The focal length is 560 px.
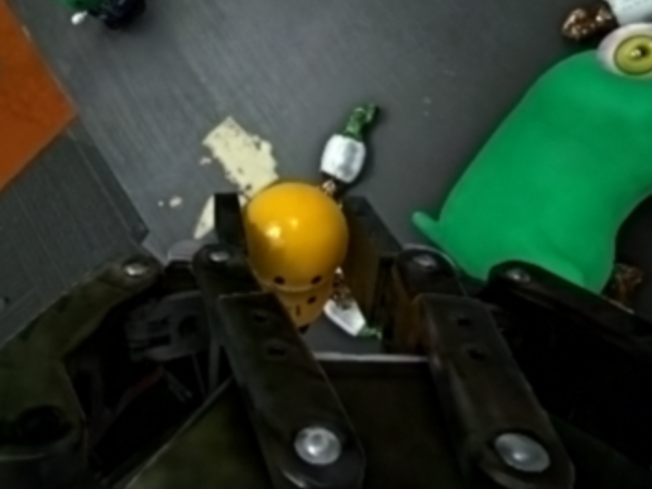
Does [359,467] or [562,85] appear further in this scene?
[562,85]

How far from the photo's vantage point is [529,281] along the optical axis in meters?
0.134

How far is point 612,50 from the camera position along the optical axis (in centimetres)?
23.4

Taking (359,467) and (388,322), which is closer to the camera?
(359,467)

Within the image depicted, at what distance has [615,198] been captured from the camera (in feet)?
0.807

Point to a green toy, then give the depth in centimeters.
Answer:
(597,146), 23.9 centimeters

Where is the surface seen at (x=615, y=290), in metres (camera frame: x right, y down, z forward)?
(0.115, 0.015, 0.285)

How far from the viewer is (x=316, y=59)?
312 mm

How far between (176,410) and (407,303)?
1.807 ft

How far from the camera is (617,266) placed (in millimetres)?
285

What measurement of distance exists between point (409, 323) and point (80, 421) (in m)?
0.065

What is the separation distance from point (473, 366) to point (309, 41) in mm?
257

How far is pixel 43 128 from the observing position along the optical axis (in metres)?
1.202

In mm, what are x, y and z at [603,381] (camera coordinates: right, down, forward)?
(46, 23, 122)

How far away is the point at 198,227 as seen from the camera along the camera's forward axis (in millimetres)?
333

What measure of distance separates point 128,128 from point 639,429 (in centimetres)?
30.3

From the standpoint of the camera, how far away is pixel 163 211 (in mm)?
337
